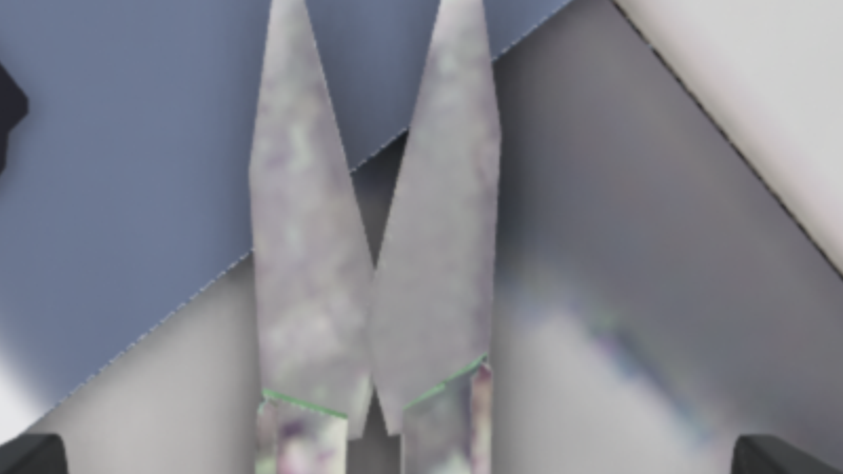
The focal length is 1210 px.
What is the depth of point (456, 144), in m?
0.10
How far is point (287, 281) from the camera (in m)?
0.10
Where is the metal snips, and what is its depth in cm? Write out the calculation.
Location: (437, 239)
Edges: (261, 384), (492, 384)
Apparent span = 492 − 261 = 231 px
Real span ≈ 1.9 cm
Depth = focal length × real span ÷ apparent span = 1210 × 1.9 ÷ 231 = 10.0 cm
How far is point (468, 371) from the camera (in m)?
0.10
